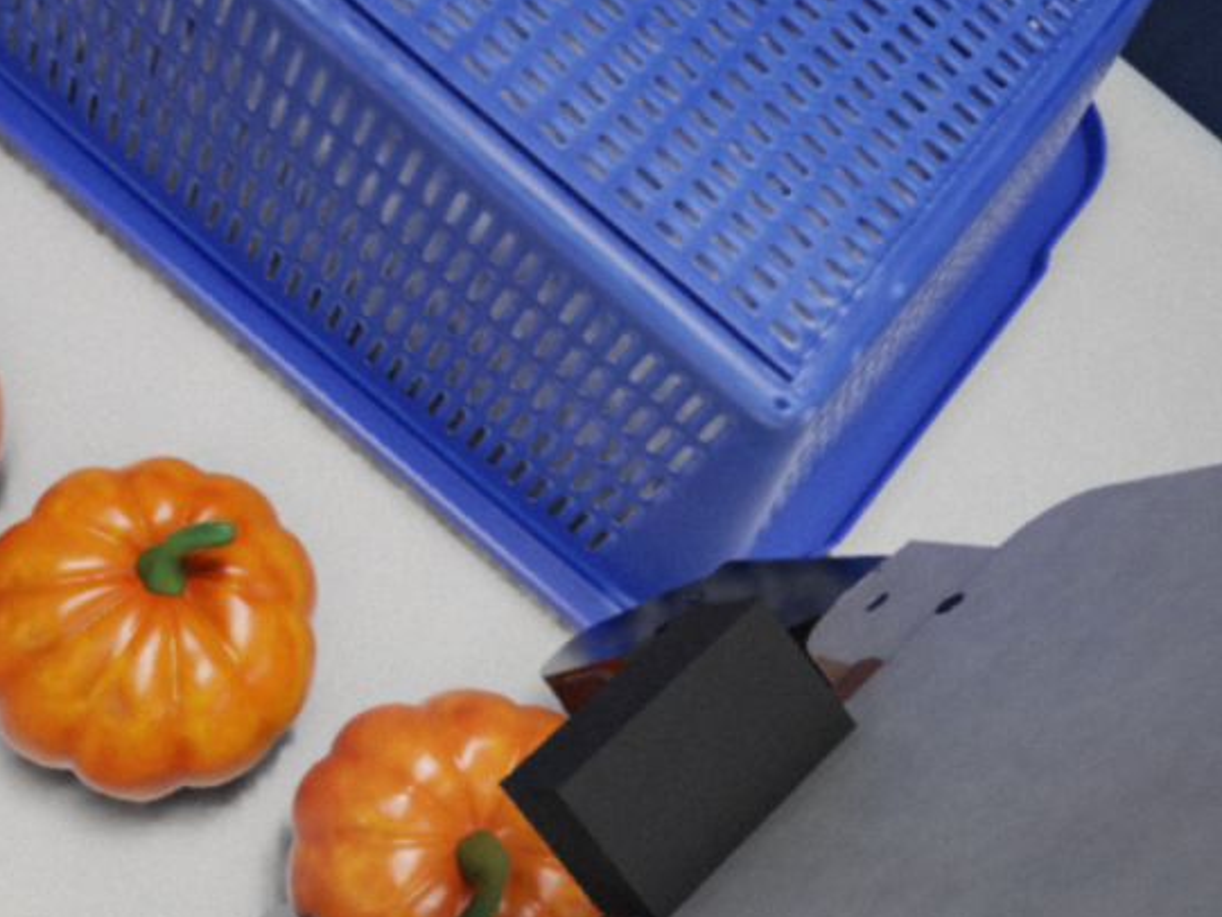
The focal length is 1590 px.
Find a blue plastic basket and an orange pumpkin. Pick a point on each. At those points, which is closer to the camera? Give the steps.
Blue plastic basket: at (823, 441), depth ≈ 42.9 cm
Orange pumpkin: at (86, 635), depth ≈ 36.4 cm
Comparison: 36.4 < 42.9
Closer: orange pumpkin
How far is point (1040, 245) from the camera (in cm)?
52.2
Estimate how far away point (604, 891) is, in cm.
21.8
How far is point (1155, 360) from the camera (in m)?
0.525
